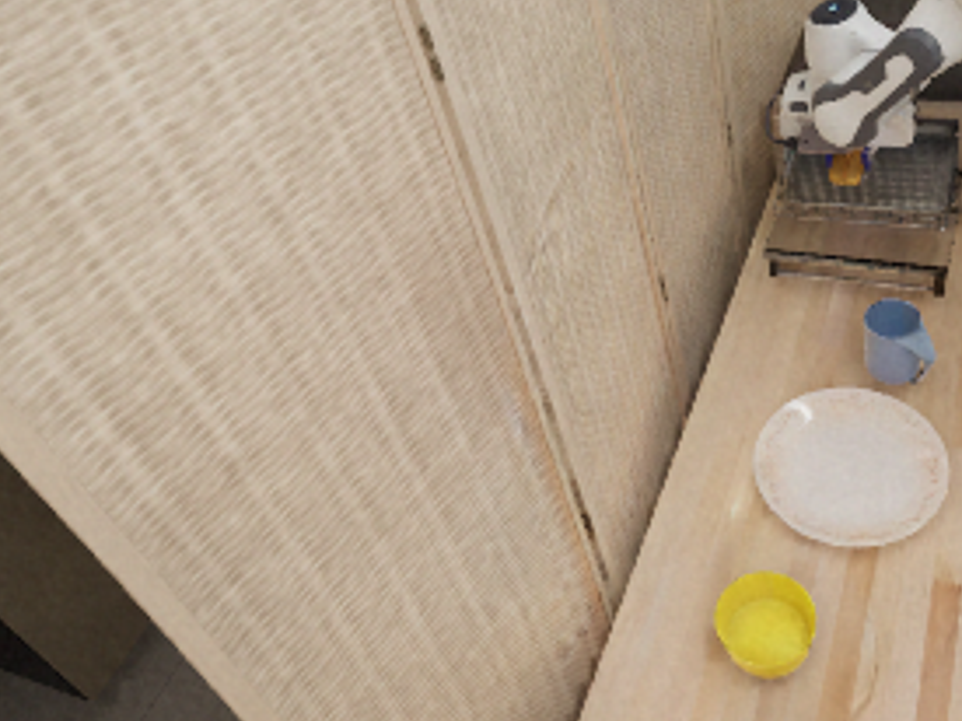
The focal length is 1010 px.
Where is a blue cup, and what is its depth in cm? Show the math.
Pixel: (890, 327)
Edges: (900, 301), (900, 385)
Size in pixels = 385 - 301 = 84 px
Actual size: about 11.8 cm
Depth = focal length * actual size / size in pixels = 1010 * 11.8 / 84 = 141.9 cm
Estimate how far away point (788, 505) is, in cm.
133.1
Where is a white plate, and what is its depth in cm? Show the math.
Pixel: (816, 467)
Edges: (752, 467), (947, 467)
Size in pixels = 947 - 752 = 195 px
Actual size: about 25.4 cm
Depth = focal length * actual size / size in pixels = 1010 * 25.4 / 195 = 131.6 cm
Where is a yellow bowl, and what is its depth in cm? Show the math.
Pixel: (785, 624)
Edges: (729, 584), (804, 659)
Size in pixels = sqrt((804 - 729)^2 + (659 - 584)^2) = 106 px
Actual size: about 12.2 cm
Depth = focal length * actual size / size in pixels = 1010 * 12.2 / 106 = 116.2 cm
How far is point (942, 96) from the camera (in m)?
1.60
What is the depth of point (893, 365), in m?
1.43
